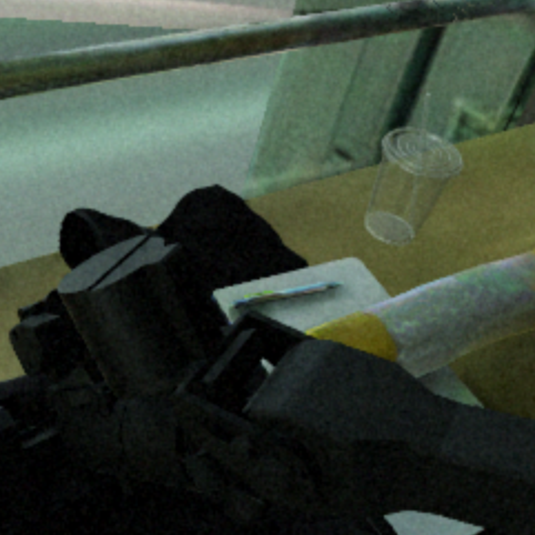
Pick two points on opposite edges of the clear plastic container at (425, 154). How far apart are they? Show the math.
Actual size ≈ 9.2 cm
Edge pixels: (381, 140), (461, 166)
Apparent size = √((461 - 381)² + (166 - 140)²) = 84 px
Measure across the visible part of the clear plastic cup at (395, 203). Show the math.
Actual size ≈ 7.0 cm
Edge pixels: (370, 194), (428, 216)
Apparent size = √((428 - 370)² + (216 - 194)²) = 62 px
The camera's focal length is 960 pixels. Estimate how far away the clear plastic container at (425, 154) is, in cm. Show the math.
Distance from the camera = focal length · actual size / apparent size = 960 · 9.2 / 84 = 105.1 cm
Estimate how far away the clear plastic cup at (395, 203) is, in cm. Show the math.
Distance from the camera = focal length · actual size / apparent size = 960 · 7.0 / 62 = 108.4 cm
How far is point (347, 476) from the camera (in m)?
0.408
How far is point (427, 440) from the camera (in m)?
0.400
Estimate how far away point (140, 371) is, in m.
0.449
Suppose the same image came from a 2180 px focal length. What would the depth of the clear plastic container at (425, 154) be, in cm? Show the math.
Distance from the camera = focal length · actual size / apparent size = 2180 · 9.2 / 84 = 238.8 cm
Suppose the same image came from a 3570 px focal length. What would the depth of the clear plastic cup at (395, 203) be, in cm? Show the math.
Distance from the camera = focal length · actual size / apparent size = 3570 · 7.0 / 62 = 403.1 cm
